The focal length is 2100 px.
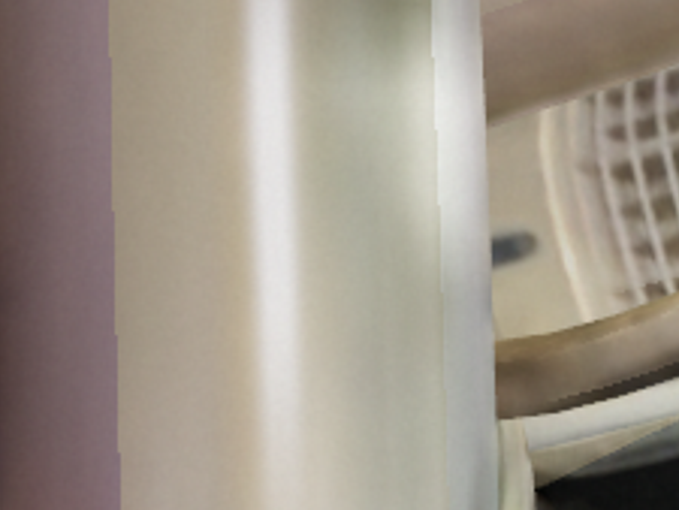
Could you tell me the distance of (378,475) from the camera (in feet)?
0.247

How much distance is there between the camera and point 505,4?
18.00 inches

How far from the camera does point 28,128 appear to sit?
0.077 metres

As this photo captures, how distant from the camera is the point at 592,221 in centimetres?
156.9

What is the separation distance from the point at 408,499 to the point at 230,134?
15 millimetres

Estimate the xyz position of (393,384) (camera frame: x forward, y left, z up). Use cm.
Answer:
(7.6, -0.2, -0.5)

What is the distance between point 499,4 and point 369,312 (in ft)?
1.273

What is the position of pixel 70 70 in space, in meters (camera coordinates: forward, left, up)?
(0.075, 0.010, 0.007)

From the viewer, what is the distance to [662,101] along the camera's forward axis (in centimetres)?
156.6

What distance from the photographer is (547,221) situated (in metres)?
1.593

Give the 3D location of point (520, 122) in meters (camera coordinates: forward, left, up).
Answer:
(1.641, -0.141, 0.104)

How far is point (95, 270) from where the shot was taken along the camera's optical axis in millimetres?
74

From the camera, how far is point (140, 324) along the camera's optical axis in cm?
7.4

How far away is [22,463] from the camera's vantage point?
0.076m
